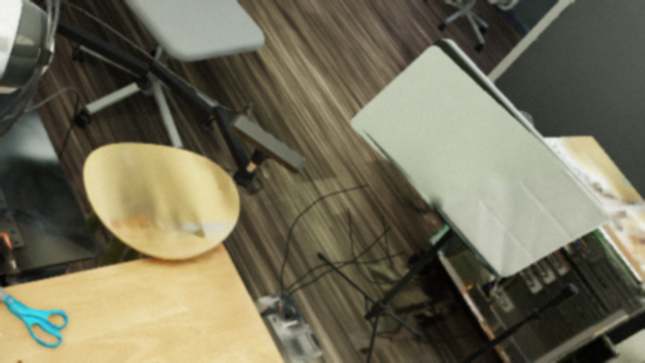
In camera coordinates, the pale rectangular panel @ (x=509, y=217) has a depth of 6 feet.
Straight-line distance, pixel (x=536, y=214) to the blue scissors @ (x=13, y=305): 4 feet.
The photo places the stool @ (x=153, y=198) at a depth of 5 feet.
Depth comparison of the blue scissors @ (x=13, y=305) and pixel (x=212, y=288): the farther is pixel (x=212, y=288).
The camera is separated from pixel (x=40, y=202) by 5 feet.
